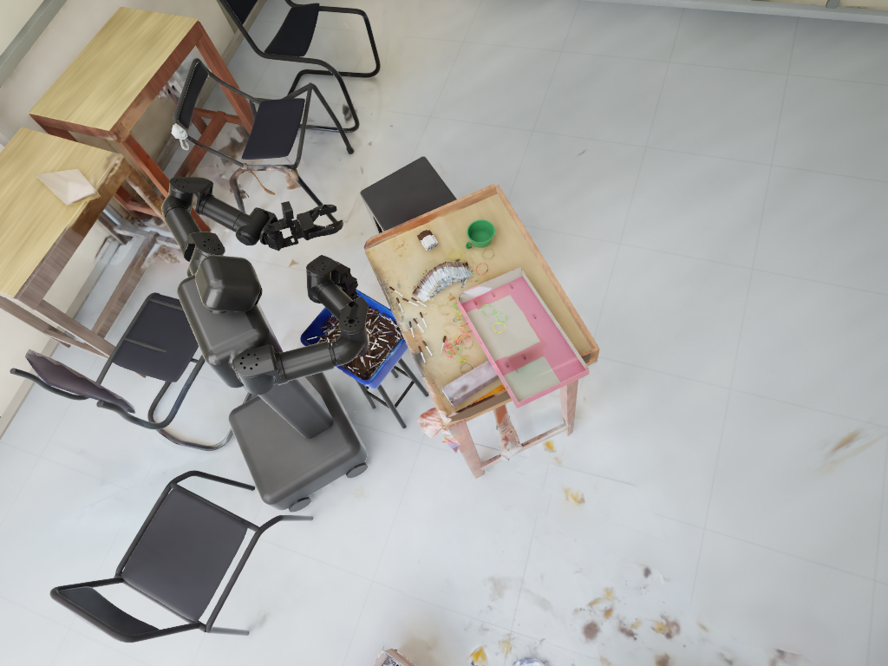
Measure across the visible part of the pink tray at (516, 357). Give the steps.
True size ~ 25.8 cm
Opposite edges: (486, 355), (553, 316)
Size in pixels = sqrt((553 - 486)**2 + (355 - 316)**2) = 78 px
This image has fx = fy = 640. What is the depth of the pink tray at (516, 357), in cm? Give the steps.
Distance from the camera = focal length * true size / size in pixels = 640 * 25.8 / 78 = 211.7 cm
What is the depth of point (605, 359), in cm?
287.5
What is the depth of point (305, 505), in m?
2.791
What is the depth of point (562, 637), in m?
2.450
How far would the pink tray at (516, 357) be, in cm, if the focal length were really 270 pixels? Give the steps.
Distance from the camera = focal length * true size / size in pixels = 270 * 25.8 / 78 = 89.3 cm
